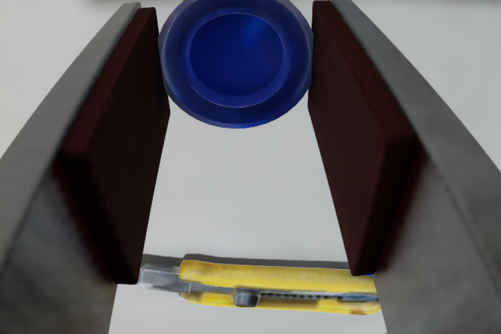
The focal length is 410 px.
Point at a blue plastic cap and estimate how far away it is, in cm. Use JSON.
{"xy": [262, 73], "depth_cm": 7.9}
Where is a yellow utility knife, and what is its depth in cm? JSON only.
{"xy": [215, 279], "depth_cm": 21.0}
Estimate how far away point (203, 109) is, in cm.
8.2
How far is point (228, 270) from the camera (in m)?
0.214
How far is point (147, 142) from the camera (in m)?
0.061
